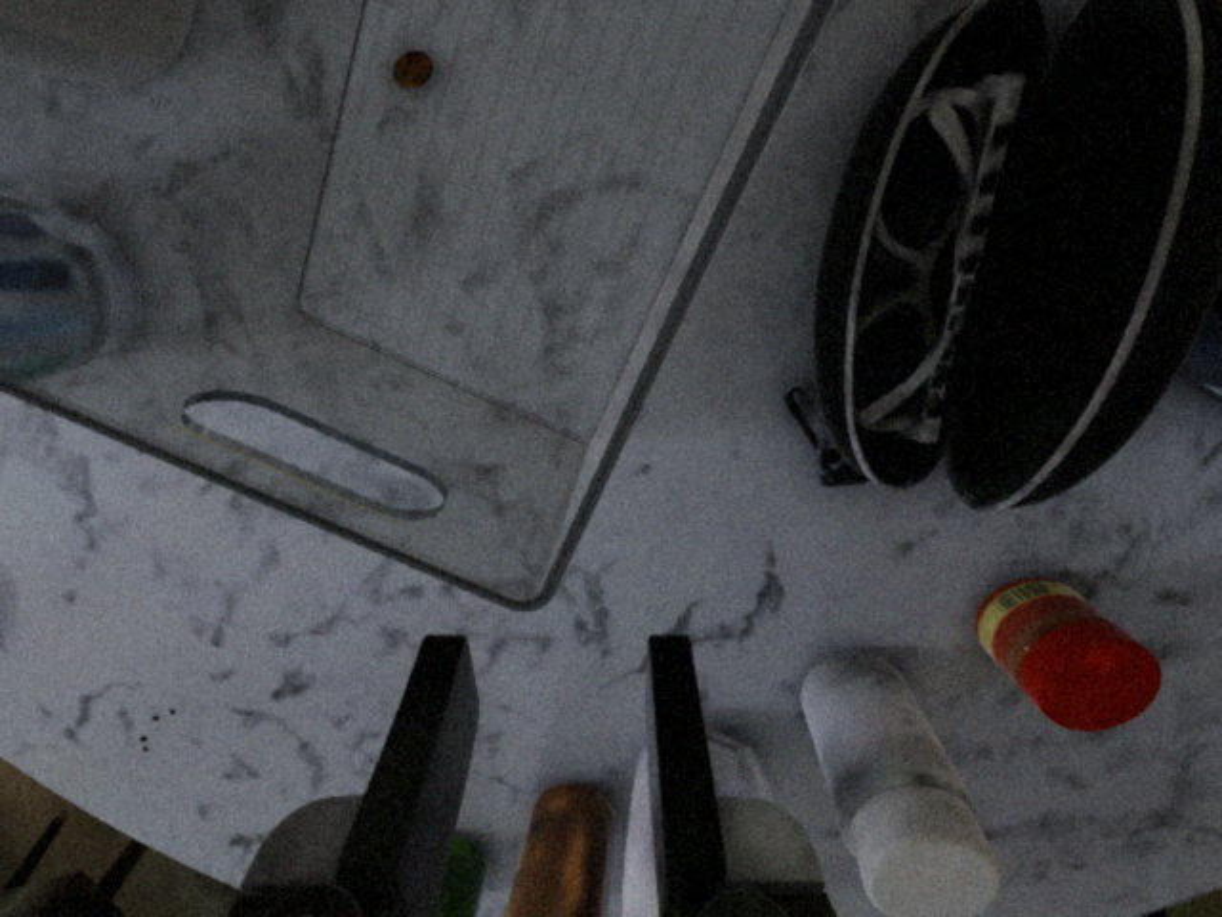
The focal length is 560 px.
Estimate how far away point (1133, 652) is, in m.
0.22
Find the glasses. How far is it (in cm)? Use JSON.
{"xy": [940, 170], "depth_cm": 19.5}
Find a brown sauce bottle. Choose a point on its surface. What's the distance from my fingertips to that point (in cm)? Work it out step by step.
Where the fingertips would meet: pixel (561, 668), depth ≈ 10.3 cm
Brown sauce bottle: pixel (583, 818), depth ≈ 30.8 cm
Forward = object depth − fingertip depth = 30.8 − 10.3 = 20.5 cm
Right of the fingertips ≈ -0.6 cm
Down from the fingertips ≈ 15.8 cm
Total distance = √(forward² + right² + down²) = √(20.5² + (-0.6)² + 15.8²) = 25.9 cm
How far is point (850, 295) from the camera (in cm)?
17.9
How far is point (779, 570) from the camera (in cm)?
27.3
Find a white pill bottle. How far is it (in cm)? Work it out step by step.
Location: (865, 757)
Edge pixels: (821, 765), (933, 731)
Size in pixels = √((933 − 821)² + (765 − 731)²) = 117 px
True size ≈ 4.9 cm
Depth = focal length × true size ÷ size in pixels = 560 × 4.9 ÷ 117 = 23.5 cm
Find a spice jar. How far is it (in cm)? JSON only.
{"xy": [1032, 598], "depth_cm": 24.7}
